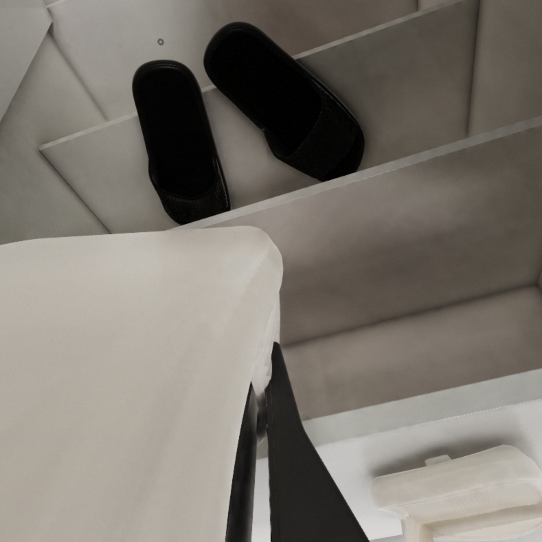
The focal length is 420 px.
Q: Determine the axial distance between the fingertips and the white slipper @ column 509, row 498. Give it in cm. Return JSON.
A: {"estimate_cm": 6.6}
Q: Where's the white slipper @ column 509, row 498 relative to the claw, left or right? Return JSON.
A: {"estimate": "right"}
